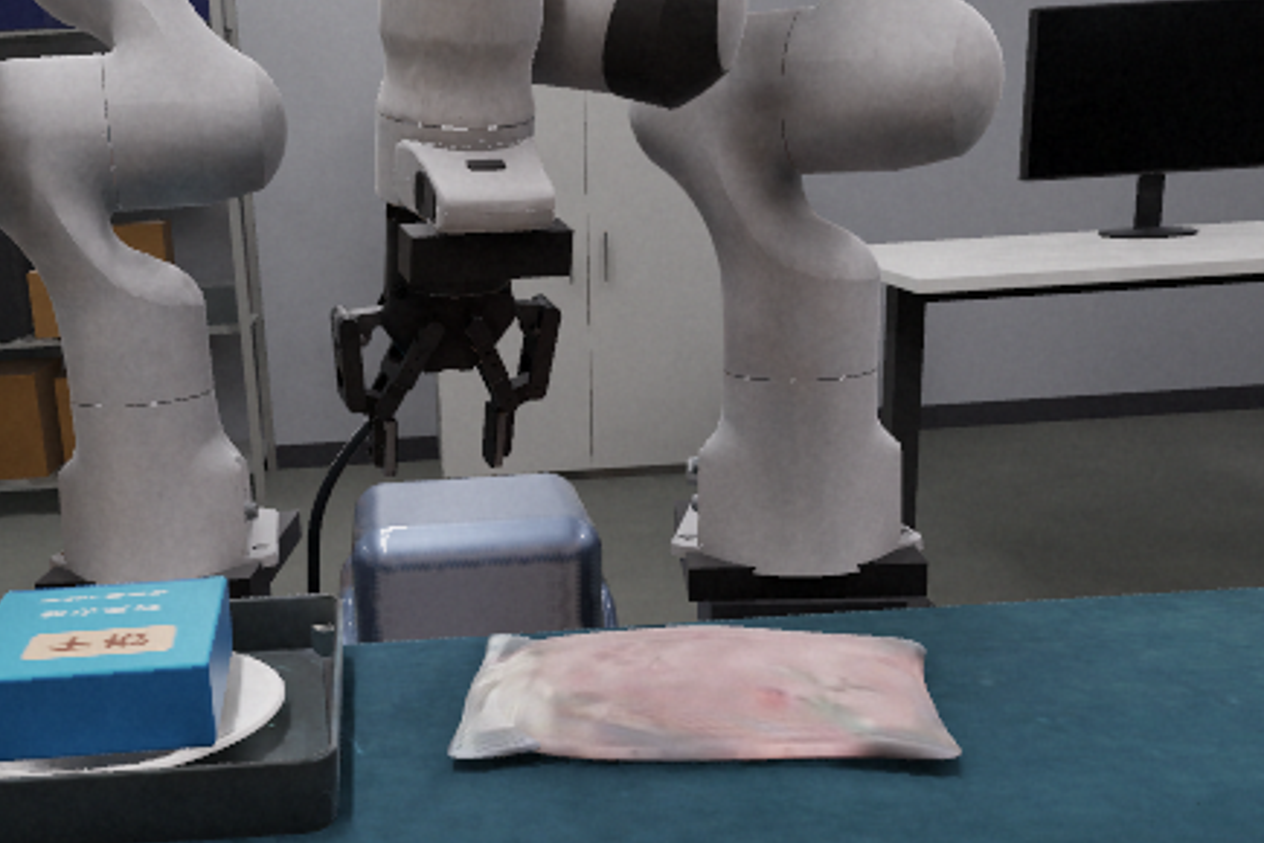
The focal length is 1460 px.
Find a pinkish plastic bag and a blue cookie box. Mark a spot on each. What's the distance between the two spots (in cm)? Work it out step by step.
Pinkish plastic bag: at (826, 684), depth ≈ 84.7 cm
Blue cookie box: at (167, 672), depth ≈ 79.5 cm
Gap in the image plane ≈ 37.3 cm
Depth gap = 84.7 - 79.5 = 5.2 cm
Straight-line distance = sqrt(gap in the image plane^2 + depth gap^2) = sqrt(37.3^2 + 5.2^2) = 37.7 cm
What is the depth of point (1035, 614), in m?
1.008
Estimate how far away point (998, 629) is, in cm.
98.5
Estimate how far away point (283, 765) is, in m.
0.740
